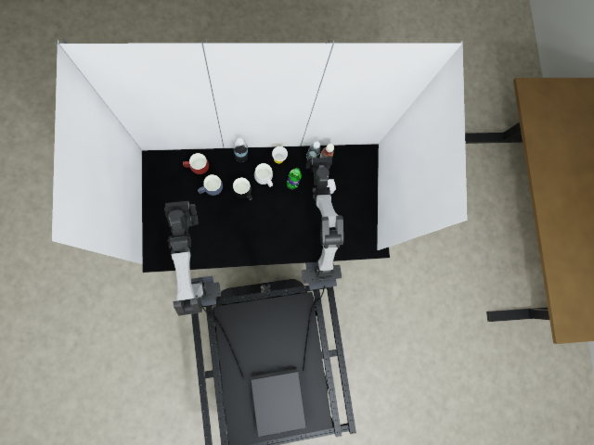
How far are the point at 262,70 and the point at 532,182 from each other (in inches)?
67.27

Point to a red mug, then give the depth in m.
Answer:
[197, 166], 2.116 m

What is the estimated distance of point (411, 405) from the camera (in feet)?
9.072

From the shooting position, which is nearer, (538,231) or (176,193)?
(176,193)

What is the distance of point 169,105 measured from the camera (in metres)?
1.636

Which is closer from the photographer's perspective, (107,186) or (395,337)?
(107,186)

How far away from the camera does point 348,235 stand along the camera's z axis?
7.030 feet

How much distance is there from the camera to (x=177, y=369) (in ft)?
8.709

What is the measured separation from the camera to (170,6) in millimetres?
3064

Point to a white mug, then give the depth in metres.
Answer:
[264, 172], 2.148 metres

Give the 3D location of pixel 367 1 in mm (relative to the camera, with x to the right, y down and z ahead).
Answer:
(543, -1716, 3238)

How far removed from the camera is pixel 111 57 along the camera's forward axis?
129.4cm

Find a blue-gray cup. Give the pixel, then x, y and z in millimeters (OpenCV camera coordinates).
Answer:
(209, 183), at (-443, -199, 2108)

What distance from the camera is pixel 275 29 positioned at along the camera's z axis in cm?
311.9

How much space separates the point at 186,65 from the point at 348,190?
1.091 m

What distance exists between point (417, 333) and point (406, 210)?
140.0 centimetres

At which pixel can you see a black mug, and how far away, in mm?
[244, 186], 2125 mm

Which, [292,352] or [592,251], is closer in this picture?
[292,352]

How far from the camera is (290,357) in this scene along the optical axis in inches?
81.63

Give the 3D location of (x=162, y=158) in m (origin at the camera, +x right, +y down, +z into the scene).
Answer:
(-0.678, -0.321, 2.111)

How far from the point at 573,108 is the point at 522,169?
29.93 inches
